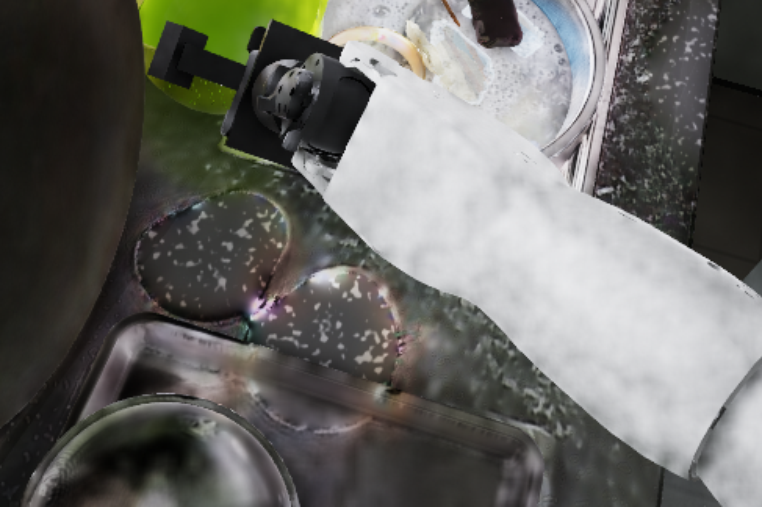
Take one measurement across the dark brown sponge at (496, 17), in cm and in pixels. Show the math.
Actual span ≈ 5.4 cm
Endpoints: (471, 21), (517, 14)
Span in pixels = √((517 - 471)² + (21 - 14)²) = 47 px
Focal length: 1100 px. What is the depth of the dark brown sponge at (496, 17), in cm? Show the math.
Depth = focal length × actual span / span in pixels = 1100 × 5.4 / 47 = 126.4 cm
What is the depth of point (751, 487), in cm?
51.0
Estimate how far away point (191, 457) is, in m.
0.79
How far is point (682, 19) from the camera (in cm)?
123.9
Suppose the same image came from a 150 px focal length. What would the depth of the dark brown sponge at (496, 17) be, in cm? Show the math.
Depth = focal length × actual span / span in pixels = 150 × 5.4 / 47 = 17.2 cm
